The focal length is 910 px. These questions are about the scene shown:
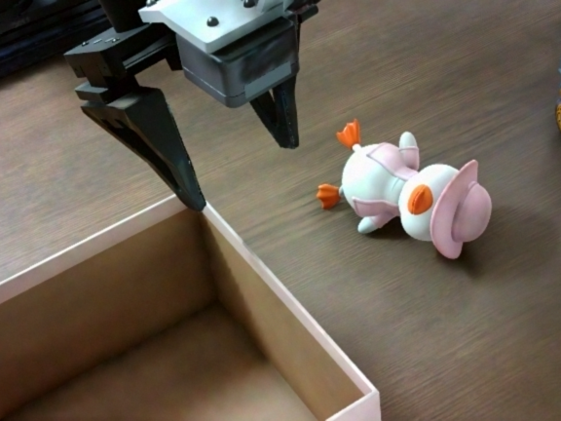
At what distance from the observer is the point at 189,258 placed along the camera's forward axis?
0.57 m

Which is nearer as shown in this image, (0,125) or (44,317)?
(44,317)

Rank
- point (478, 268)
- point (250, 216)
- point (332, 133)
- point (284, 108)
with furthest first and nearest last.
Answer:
1. point (332, 133)
2. point (250, 216)
3. point (478, 268)
4. point (284, 108)

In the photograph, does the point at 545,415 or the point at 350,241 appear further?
the point at 350,241

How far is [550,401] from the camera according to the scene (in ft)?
1.74

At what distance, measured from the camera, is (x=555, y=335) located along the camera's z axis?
563mm

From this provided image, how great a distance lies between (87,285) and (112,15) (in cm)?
17.3

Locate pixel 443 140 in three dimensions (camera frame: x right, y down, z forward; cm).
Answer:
(12.6, -5.4, 70.7)

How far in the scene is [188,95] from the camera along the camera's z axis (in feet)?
2.59

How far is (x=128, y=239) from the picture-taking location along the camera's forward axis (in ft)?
1.76

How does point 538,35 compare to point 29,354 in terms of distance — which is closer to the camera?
point 29,354

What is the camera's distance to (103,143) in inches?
29.65

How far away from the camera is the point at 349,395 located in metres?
0.46

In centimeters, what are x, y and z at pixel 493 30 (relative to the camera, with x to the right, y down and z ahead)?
(18.7, -15.8, 80.5)

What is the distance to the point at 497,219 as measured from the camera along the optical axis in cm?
64.0

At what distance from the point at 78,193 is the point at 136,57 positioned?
304 millimetres

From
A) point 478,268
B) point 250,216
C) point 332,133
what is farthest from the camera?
point 332,133

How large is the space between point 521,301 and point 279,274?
16.0cm

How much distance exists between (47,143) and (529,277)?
407 mm

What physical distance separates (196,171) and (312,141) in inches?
3.74

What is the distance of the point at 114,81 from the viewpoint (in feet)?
1.44

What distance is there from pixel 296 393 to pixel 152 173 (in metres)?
0.25

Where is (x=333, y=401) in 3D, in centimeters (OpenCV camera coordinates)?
(2.8, 10.3, 48.9)
